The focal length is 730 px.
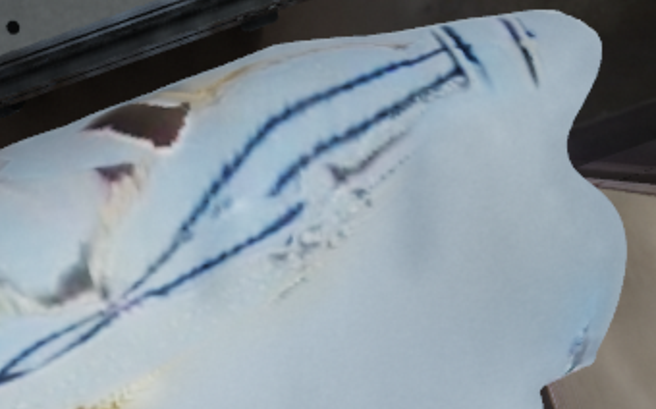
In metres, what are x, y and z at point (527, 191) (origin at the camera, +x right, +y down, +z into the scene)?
(0.047, -0.003, 0.172)

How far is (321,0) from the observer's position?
0.926 metres

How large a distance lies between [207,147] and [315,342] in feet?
0.163

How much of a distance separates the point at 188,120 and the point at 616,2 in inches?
35.12

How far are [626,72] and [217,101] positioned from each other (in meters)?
0.881

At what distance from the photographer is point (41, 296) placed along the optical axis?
0.523 feet

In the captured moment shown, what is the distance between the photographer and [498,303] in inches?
6.79

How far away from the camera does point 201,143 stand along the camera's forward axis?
0.164 metres

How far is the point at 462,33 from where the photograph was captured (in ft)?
0.606

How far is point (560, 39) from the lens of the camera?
0.189m

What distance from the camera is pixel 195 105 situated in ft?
0.562

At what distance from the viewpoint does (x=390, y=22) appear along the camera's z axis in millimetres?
930

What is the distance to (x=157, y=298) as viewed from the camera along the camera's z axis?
16.0cm

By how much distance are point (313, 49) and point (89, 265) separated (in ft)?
0.243

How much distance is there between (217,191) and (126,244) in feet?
0.076

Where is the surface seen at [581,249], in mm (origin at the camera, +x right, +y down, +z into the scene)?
(62, 11, 179)

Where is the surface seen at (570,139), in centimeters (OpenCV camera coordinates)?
(31.0, -8.2, 94.4)
